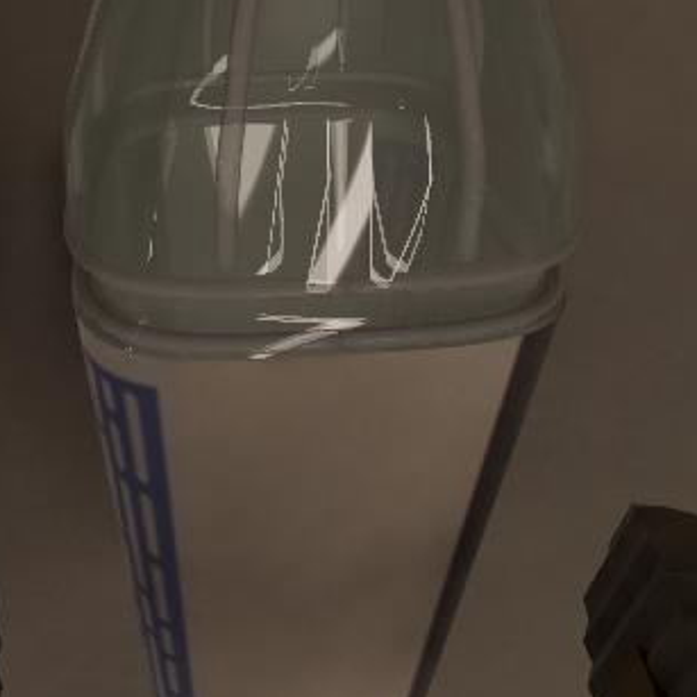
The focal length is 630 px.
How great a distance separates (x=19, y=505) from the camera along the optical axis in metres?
0.169

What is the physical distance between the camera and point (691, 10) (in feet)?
0.364

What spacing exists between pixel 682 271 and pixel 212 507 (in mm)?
123

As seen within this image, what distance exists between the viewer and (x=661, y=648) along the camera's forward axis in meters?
0.095

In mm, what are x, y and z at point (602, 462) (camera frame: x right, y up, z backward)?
(67, -28, -204)

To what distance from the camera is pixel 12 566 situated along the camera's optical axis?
188 millimetres

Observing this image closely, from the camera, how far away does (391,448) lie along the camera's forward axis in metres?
0.078

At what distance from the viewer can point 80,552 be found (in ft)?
0.620

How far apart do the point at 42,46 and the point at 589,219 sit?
11.3 cm

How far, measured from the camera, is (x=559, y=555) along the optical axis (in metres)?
0.238

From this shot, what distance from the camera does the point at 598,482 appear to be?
0.211 meters

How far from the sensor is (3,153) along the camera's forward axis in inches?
3.89

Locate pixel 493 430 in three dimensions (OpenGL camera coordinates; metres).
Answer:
(0.016, -0.008, -0.081)

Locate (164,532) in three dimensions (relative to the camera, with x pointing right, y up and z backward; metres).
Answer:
(-0.025, -0.023, -0.084)

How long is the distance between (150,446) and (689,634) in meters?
0.066
